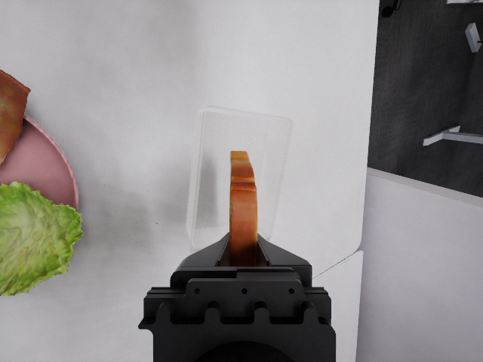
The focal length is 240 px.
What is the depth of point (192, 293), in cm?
10.4
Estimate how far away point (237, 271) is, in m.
0.118
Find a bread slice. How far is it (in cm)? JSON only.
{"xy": [244, 231], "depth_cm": 17.0}
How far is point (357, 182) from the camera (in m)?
0.550
